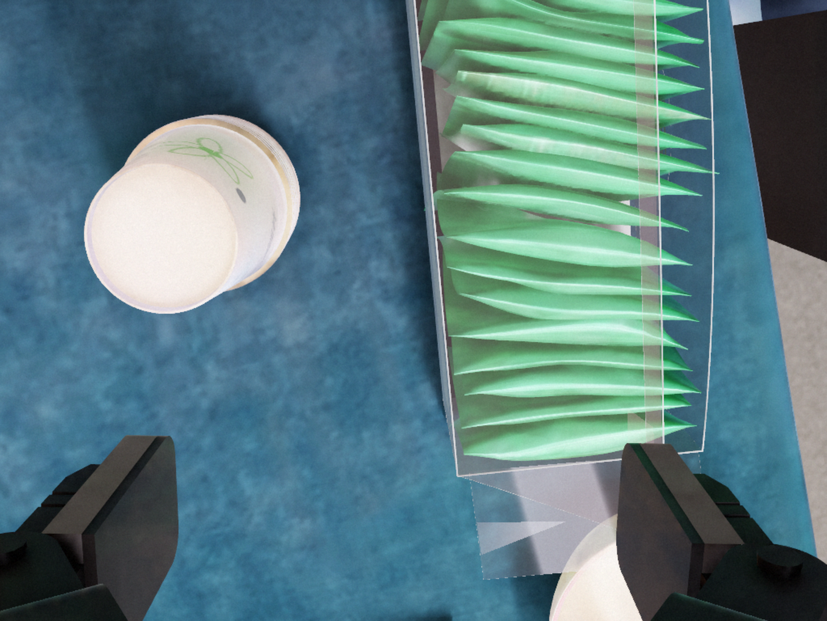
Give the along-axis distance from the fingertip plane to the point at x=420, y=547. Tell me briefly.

28.7 cm forward.

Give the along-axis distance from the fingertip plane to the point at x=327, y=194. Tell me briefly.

28.3 cm forward.

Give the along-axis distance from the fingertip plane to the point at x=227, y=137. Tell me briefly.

23.0 cm forward.

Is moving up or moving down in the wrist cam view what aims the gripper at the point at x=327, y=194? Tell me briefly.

The answer is up.

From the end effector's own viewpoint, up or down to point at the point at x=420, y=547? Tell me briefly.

It's down.

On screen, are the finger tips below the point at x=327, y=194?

Yes.

